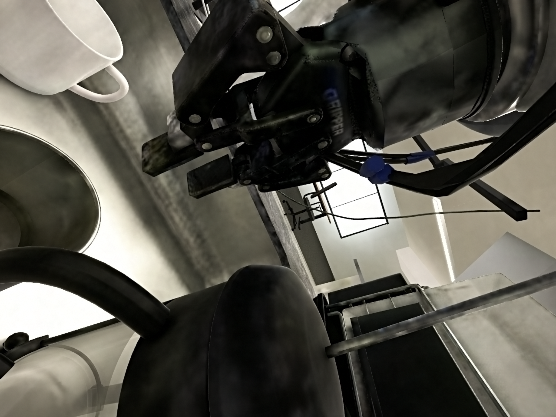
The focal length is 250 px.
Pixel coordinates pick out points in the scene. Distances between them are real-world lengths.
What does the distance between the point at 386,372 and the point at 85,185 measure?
296 mm

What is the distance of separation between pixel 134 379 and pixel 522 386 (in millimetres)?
278

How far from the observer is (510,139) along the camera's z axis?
6.8cm

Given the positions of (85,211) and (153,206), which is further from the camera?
(153,206)

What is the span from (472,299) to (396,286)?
0.260 meters

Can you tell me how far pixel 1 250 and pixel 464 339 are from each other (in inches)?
13.59

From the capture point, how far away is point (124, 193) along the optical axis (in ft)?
1.064

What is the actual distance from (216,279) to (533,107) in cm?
44.2

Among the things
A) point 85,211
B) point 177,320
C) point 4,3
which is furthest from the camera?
point 4,3

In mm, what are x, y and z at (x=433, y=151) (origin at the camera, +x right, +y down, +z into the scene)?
(157, -58, 249)

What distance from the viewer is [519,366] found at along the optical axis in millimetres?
207

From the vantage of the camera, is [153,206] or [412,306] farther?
[153,206]

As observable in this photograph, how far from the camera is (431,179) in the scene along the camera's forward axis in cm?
9.7

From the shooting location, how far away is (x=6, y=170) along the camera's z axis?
169 millimetres

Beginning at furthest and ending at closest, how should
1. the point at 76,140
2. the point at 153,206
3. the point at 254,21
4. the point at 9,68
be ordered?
the point at 153,206
the point at 76,140
the point at 9,68
the point at 254,21

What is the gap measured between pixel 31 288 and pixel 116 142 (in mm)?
210

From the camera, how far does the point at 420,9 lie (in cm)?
9.6

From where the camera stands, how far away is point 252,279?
0.360 feet

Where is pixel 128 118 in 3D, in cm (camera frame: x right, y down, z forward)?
(-22.0, -13.3, 36.3)

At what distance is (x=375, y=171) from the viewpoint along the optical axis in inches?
4.61

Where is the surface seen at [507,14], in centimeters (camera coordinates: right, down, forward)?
(8.8, -7.4, 9.5)

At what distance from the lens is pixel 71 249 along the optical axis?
167mm
